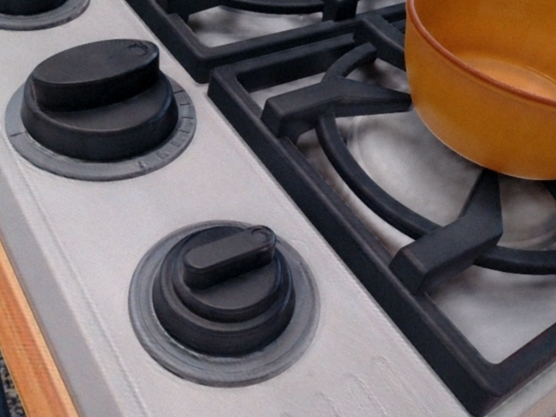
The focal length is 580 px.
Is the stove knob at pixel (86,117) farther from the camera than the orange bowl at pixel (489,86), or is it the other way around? stove knob
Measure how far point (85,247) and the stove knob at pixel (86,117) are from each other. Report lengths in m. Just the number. 0.040
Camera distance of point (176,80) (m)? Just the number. 0.207
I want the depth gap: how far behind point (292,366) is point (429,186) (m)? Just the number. 0.040
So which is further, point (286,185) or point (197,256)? point (286,185)
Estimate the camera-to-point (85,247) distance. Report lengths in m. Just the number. 0.155
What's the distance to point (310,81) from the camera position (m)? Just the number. 0.218
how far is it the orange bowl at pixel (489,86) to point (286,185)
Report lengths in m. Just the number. 0.065
